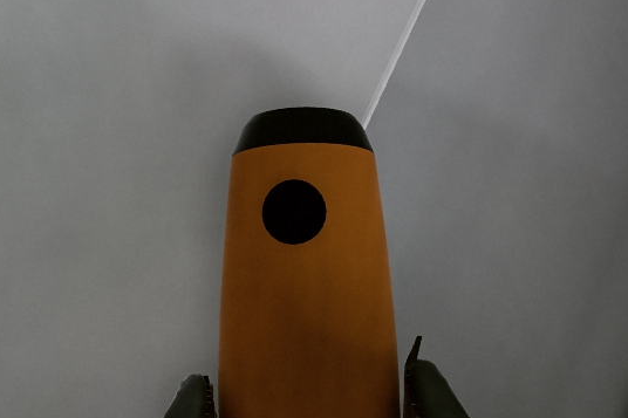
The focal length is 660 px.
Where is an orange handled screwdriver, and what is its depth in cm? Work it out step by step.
Location: (272, 312)
Edge pixels: (222, 266), (390, 266)
Size in the image = 390 − 222 = 168 px
True size ≈ 2.4 cm
Depth = focal length × true size / size in the image = 660 × 2.4 / 168 = 9.4 cm
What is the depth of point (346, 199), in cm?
9.1
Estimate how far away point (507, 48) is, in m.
0.29
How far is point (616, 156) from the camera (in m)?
0.28
